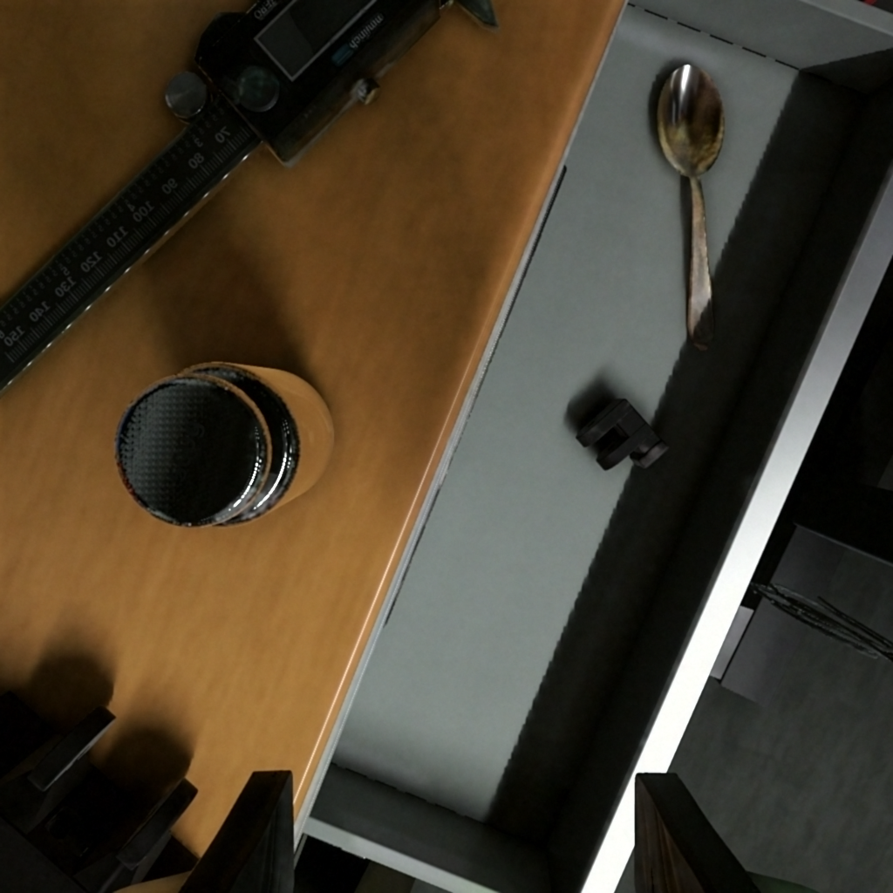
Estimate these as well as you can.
Approach-axis distance from fingertips to the metal spoon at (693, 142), please.
A: 9.5 centimetres
B: 17.0 centimetres
C: 54.8 centimetres
D: 30.5 centimetres
D
How far away from the fingertips is the digital caliper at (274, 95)?
A: 10.4 centimetres
B: 46.6 centimetres
C: 28.3 centimetres
D: 17.2 centimetres
D
Does the TCP fall short of the spot at (338, 314) after 10 centimetres along its heading?
A: No
B: Yes
A
Determine whether the spot at (726, 425) is within 30 centimetres of the end-effector fingertips.
A: No
B: Yes
A
Along the tool's pointing axis, how far past the tip is the spot at (71, 110)?
A: 7.9 centimetres
B: 4.9 centimetres
A
Where is the metal spoon left-right relative to the gripper fingers, and how far?
A: 14.1 centimetres left
B: 14.1 centimetres right
B
